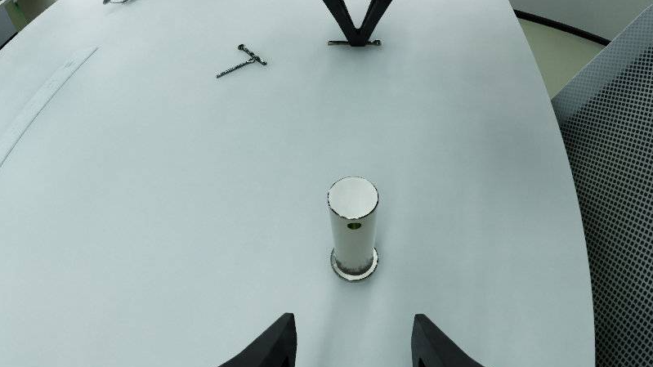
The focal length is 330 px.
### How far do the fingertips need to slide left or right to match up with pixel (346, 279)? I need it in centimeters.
left by 0.4 cm

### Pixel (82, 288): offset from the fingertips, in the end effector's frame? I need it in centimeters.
left by 18.6 cm, down by 4.4 cm, forward by 4.8 cm

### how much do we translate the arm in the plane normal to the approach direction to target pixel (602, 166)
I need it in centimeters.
right by 19.5 cm, up by 2.2 cm

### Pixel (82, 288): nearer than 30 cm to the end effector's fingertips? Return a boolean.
true

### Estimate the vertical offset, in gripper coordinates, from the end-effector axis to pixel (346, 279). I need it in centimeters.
down by 2.7 cm

